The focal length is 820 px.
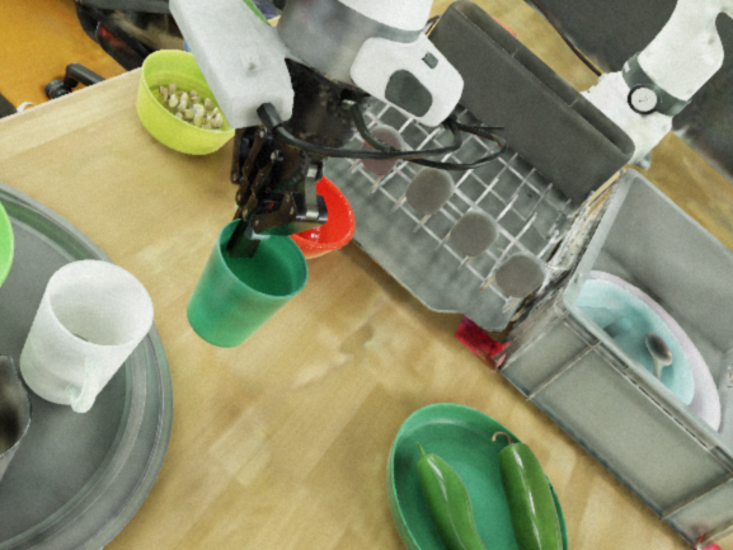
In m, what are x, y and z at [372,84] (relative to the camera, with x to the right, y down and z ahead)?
(0.004, -0.121, 0.514)

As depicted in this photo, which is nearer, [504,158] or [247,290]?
[247,290]

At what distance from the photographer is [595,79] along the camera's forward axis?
5.291 ft

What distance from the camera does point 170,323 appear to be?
689 millimetres

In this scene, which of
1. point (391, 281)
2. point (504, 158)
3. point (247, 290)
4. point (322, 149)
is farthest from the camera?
point (504, 158)

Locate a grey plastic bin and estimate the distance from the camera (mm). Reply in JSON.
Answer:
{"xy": [551, 366], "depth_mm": 850}

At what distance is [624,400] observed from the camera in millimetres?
831

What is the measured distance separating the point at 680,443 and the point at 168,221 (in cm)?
54.2

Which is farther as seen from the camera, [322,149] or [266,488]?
[266,488]

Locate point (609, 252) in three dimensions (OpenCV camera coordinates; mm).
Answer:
(343, -33, 1164)

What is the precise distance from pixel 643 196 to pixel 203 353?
679 millimetres

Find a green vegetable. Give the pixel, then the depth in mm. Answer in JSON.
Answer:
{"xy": [537, 506], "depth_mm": 735}

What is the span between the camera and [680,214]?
109.5 centimetres

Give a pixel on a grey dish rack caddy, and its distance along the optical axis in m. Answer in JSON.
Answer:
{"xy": [571, 150], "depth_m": 1.065}

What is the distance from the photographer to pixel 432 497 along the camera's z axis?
0.700 metres

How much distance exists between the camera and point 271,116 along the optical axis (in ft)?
1.482

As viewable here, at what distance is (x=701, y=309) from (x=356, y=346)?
0.590 m

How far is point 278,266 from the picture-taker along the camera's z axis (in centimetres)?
65.4

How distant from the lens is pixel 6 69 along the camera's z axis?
6.055 feet

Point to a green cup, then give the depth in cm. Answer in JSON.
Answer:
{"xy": [273, 276], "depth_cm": 65.9}

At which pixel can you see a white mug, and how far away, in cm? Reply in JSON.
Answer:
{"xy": [90, 335], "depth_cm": 62.7}

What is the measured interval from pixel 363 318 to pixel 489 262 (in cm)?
20.2
